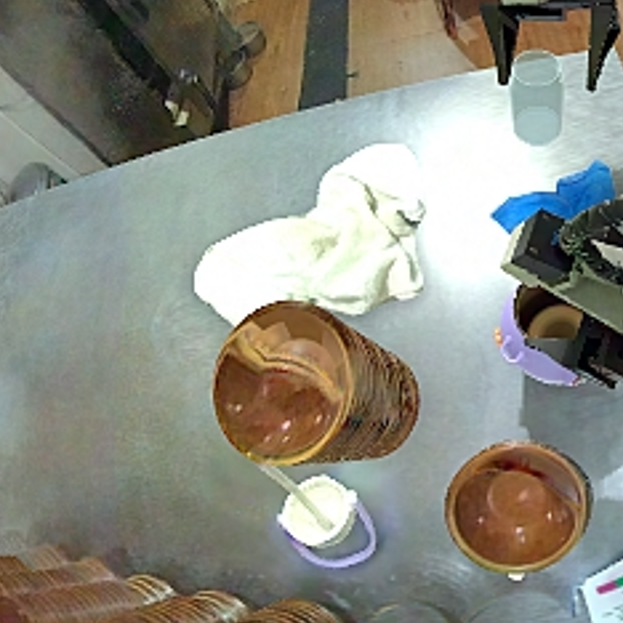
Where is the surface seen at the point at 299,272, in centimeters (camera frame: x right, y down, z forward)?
(-1.5, -4.9, 63.4)

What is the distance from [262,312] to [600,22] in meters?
0.36

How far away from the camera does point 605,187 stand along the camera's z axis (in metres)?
0.51

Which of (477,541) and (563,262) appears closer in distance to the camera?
(563,262)

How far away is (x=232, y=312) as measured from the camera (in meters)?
0.67

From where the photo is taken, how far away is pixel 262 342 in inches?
15.35

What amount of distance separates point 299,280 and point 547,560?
42.9 cm

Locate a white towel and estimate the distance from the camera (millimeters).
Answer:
(358, 208), 626 millimeters

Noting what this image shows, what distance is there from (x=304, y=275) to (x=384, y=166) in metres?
0.18

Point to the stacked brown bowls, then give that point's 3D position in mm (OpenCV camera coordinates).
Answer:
(262, 379), at (-40, 54, 391)

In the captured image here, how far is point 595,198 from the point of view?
0.51 metres

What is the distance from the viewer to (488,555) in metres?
0.36

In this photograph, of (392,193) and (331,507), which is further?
(392,193)

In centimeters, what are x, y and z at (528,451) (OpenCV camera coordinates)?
(16.7, 12.1, 36.5)

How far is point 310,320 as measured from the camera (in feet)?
1.21

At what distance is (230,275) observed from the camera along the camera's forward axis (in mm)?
691

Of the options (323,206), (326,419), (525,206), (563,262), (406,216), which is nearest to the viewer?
(563,262)

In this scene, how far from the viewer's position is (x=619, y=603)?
350 millimetres

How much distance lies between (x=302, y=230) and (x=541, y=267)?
43.4 centimetres
